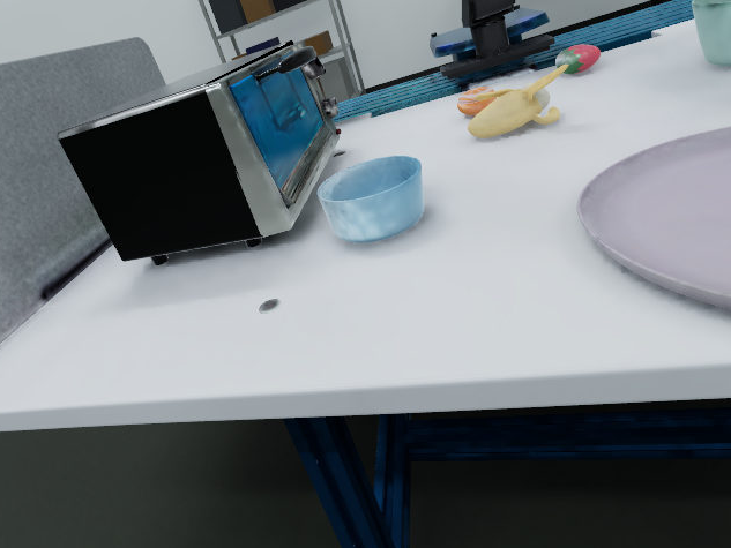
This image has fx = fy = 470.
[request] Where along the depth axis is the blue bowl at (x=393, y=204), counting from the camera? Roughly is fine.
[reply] 46 cm
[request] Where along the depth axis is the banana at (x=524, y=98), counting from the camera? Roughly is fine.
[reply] 63 cm
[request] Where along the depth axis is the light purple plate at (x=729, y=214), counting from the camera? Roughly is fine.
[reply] 38 cm
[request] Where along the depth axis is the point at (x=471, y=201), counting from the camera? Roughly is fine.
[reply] 52 cm
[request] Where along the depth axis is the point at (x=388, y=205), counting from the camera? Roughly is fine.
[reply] 46 cm
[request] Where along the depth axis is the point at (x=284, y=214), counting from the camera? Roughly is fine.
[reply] 52 cm
